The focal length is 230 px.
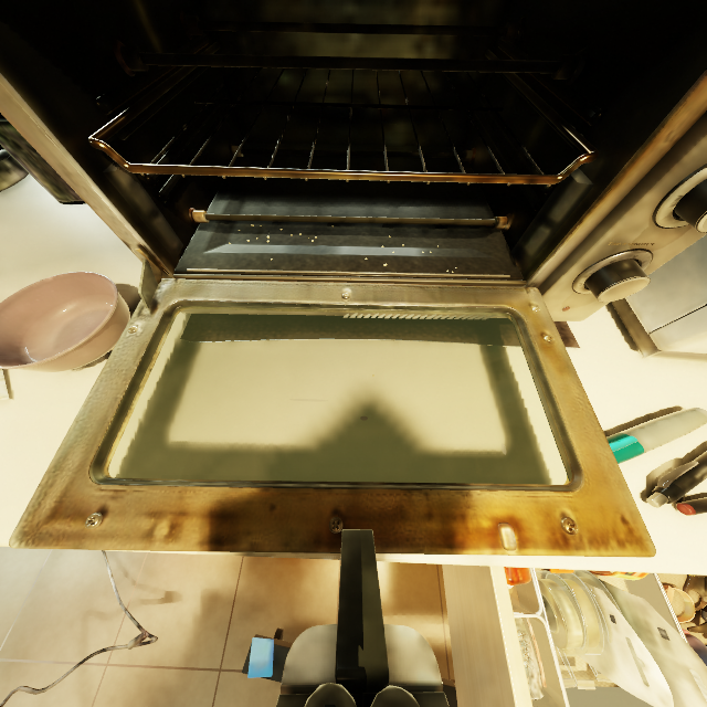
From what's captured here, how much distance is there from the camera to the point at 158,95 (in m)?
0.18

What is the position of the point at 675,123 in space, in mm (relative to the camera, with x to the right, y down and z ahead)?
(160, -114, 116)

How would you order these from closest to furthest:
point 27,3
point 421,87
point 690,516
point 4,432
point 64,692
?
point 27,3 → point 690,516 → point 4,432 → point 421,87 → point 64,692

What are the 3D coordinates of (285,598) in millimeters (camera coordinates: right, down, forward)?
(-242, 871, 834)

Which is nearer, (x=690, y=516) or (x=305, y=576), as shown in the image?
(x=690, y=516)

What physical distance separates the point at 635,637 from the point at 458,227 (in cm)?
45.3

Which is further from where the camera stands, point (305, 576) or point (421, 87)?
point (305, 576)

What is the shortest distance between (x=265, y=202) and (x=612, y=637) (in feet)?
2.00

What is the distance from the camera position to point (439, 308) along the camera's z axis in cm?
20.2

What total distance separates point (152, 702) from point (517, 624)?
1190 mm

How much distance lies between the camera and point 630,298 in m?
0.26

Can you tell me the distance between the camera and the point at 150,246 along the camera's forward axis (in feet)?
0.62

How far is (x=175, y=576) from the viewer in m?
0.86

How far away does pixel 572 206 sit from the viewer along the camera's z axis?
166 millimetres

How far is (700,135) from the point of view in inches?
4.48

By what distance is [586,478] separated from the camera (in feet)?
0.47

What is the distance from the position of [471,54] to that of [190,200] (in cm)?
35.6
